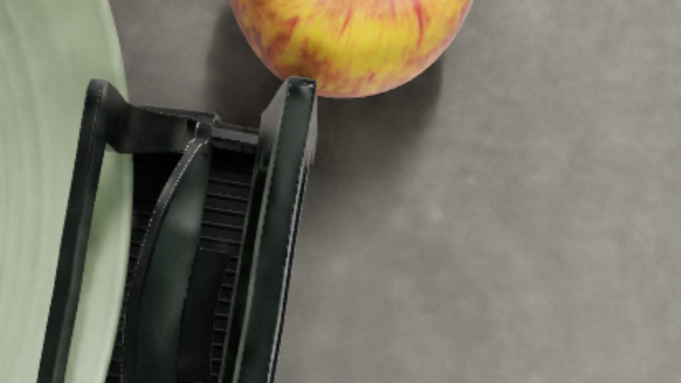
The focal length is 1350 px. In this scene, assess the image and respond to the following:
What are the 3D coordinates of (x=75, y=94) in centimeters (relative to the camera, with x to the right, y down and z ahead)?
(-7.3, -2.7, 37.1)

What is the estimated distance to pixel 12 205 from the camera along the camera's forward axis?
1.201 feet

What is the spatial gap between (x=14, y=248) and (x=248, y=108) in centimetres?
8.3

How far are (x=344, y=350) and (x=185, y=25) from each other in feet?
0.357

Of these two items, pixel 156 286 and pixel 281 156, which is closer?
pixel 281 156

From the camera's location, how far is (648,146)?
40.8 cm

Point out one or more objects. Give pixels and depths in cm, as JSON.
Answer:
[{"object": "black plate rack", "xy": [214, 208], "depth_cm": 39.1}]

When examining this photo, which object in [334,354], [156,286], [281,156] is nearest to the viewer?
[281,156]

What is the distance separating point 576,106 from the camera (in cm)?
40.9

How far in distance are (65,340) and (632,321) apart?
171 mm

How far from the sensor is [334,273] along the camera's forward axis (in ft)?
1.315

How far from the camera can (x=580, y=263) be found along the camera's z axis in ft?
1.323

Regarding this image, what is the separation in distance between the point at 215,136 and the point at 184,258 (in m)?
0.036

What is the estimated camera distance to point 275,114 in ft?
1.134

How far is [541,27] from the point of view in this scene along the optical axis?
411mm

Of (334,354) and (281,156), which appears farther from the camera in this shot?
(334,354)

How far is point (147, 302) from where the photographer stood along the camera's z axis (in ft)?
1.211

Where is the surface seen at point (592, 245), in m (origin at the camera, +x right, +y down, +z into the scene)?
(0.075, 0.016, 0.404)
